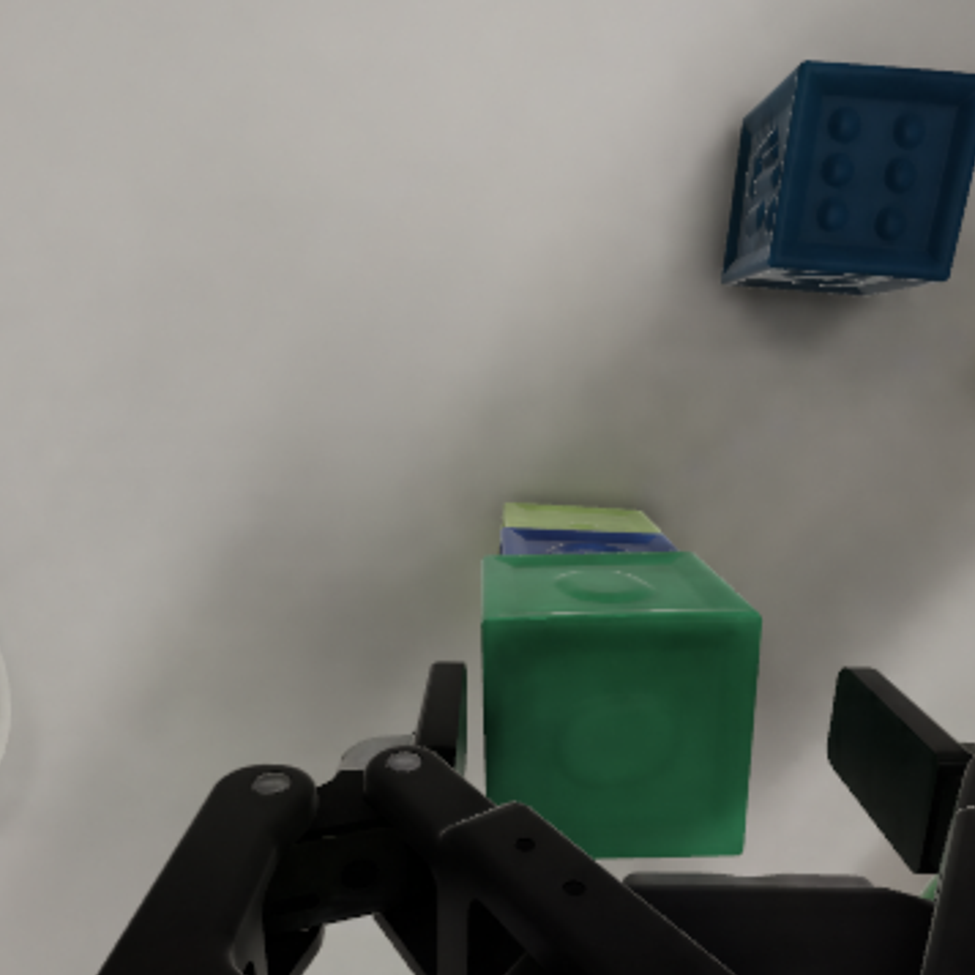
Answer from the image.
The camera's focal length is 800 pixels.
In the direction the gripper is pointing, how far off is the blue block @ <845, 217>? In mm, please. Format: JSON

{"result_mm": 98}

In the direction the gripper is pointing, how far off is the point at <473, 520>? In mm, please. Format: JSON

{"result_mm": 146}

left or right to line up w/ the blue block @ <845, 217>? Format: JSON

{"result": "right"}

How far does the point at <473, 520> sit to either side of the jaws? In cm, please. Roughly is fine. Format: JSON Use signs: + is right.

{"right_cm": -4}

